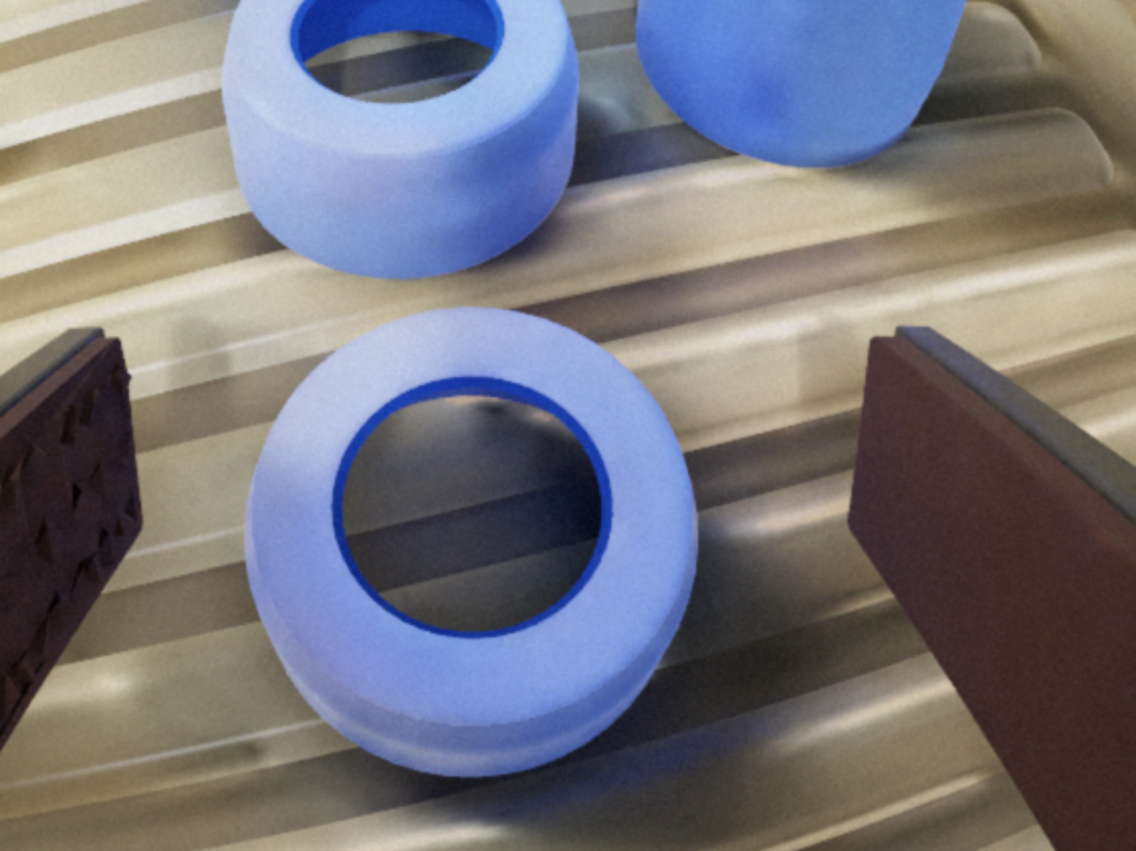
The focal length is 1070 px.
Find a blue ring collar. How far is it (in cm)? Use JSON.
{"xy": [380, 682], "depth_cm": 8.7}
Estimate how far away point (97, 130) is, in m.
0.142
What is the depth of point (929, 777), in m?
0.103
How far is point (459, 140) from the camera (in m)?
0.109
